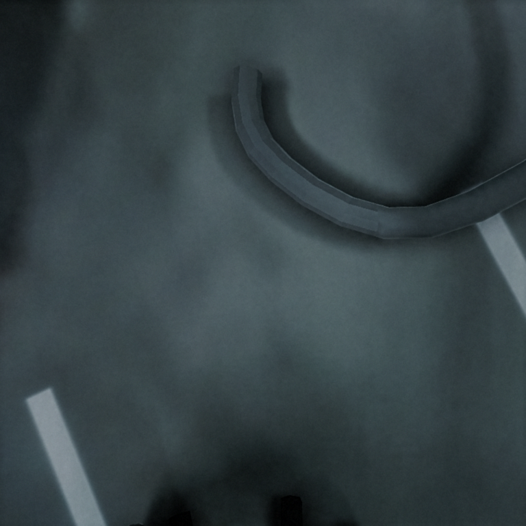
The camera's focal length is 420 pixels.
<question>Is the grey curved cord near <298, 185> higher or lower than the gripper's aim point in the wrist camera, and by what distance?
1. up: 0.07 metres
2. down: 0.07 metres</question>
<answer>1</answer>
<question>Does point <522, 235> lie left or right of the jaws?
1. left
2. right</question>
<answer>2</answer>
<question>Along the gripper's own up/down axis, how far is point <183, 436> from the gripper's pointing line?</question>
<answer>up: 0.02 metres</answer>
<question>Is point <50, 387> leftward or rightward of the gripper?
1. left
2. right</question>
<answer>1</answer>
<question>Determine the axial distance between the fingertips and the grey curved cord near <298, 185>.
1. 0.02 metres
2. 0.04 metres</question>
<answer>1</answer>
<question>how far forward must the claw go to be level with point <50, 387></question>
<answer>0.02 metres</answer>
<question>How far forward is point <522, 235>, measured from the fingertips along where the gripper points?</question>
<answer>0.03 metres</answer>
